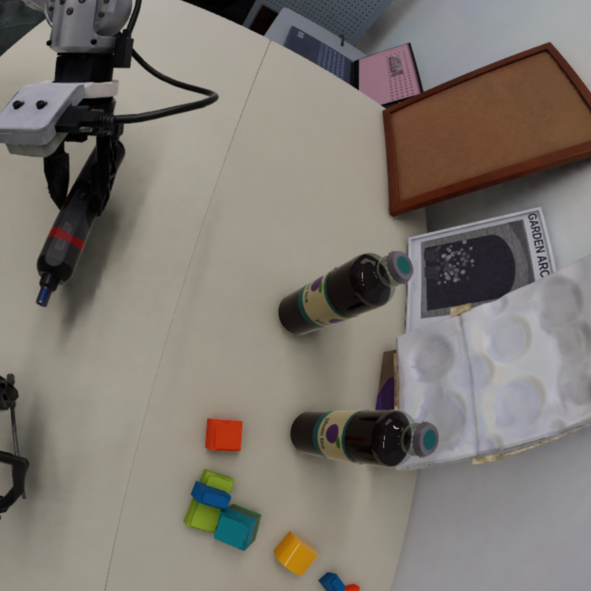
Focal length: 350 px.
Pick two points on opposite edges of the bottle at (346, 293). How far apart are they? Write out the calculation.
Actual size ≈ 5.2 cm
Endpoints: (334, 268), (358, 316)
Apparent size = √((358 - 334)² + (316 - 268)²) = 54 px
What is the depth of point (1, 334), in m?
0.28
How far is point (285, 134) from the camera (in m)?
0.52
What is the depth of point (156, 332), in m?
0.35
